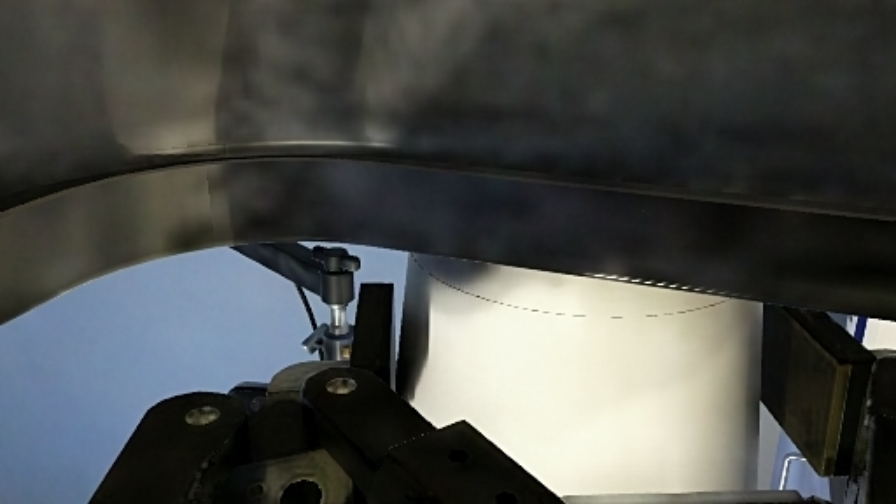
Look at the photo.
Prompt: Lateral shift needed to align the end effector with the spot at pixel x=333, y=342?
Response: left by 3.5 inches

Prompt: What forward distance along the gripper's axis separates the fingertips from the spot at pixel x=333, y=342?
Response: approximately 15.2 inches

